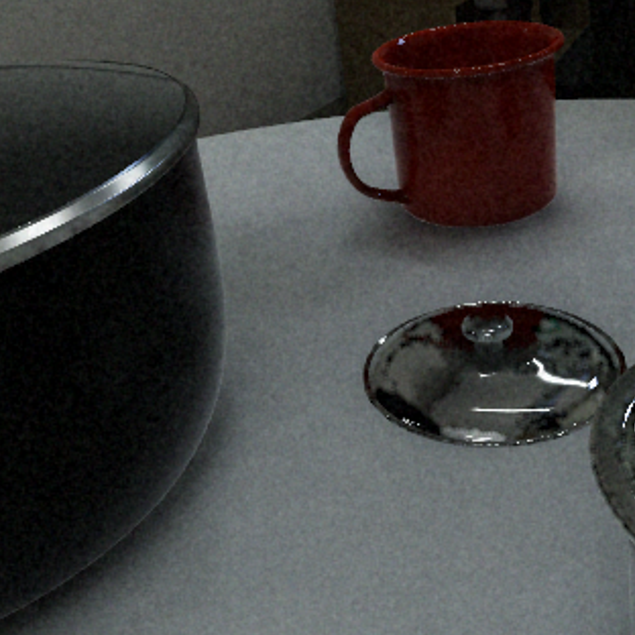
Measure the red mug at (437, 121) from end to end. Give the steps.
True size ≈ 10.0 cm
Edges: (344, 118), (555, 127)
Apparent size = √((555 - 344)² + (127 - 118)²) = 211 px
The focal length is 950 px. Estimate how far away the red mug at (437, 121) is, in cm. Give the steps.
Depth = focal length × true size / apparent size = 950 × 10.0 / 211 = 45.0 cm
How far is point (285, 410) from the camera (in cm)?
34.3
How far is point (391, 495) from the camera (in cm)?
29.2
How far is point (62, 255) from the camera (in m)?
0.24
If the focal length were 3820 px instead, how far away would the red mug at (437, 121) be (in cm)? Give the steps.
Depth = focal length × true size / apparent size = 3820 × 10.0 / 211 = 181.0 cm
